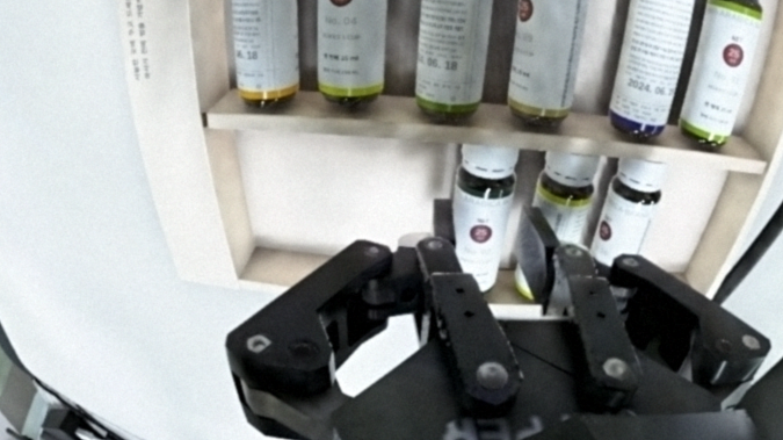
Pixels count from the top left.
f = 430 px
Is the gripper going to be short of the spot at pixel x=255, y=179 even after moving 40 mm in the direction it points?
No.
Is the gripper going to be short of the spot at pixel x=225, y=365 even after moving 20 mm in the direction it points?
Yes.
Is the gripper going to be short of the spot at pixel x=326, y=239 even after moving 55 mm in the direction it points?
No.
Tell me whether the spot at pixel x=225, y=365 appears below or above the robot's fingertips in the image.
Below.
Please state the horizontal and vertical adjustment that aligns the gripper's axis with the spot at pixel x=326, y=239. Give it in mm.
72 mm left; 23 mm down.
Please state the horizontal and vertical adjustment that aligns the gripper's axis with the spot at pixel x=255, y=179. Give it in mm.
103 mm left; 11 mm up.
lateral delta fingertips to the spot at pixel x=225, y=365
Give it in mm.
171 mm left.
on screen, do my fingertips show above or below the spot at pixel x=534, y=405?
Above.
